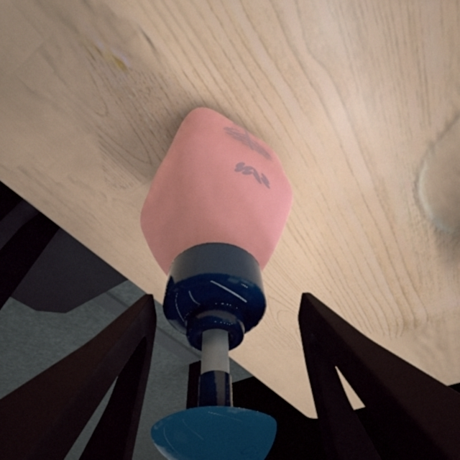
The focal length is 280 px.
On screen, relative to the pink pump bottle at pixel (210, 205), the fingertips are lower.
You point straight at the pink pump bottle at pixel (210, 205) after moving 1 cm to the left and 3 cm up.
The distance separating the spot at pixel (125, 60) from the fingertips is 15 cm.
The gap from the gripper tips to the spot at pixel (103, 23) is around 16 cm.
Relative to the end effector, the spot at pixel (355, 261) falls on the right.
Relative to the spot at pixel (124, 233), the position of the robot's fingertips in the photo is lower.
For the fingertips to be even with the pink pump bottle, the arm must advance 2 cm.
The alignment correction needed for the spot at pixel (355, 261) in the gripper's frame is 12 cm to the right and 8 cm down.
